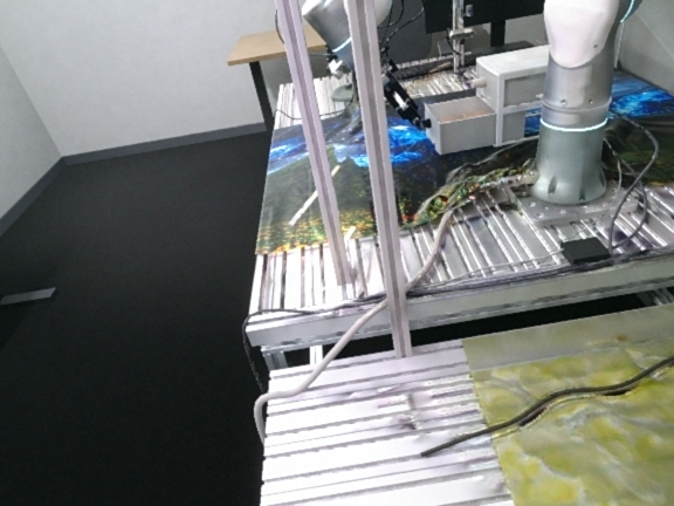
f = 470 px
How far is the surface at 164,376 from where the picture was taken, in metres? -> approximately 1.83 m
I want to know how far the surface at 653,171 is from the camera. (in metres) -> approximately 1.05 m
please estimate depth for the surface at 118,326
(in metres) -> approximately 2.13 m
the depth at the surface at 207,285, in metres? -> approximately 2.26 m
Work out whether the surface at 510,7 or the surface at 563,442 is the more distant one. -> the surface at 510,7
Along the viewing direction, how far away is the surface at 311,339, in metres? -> approximately 0.91 m
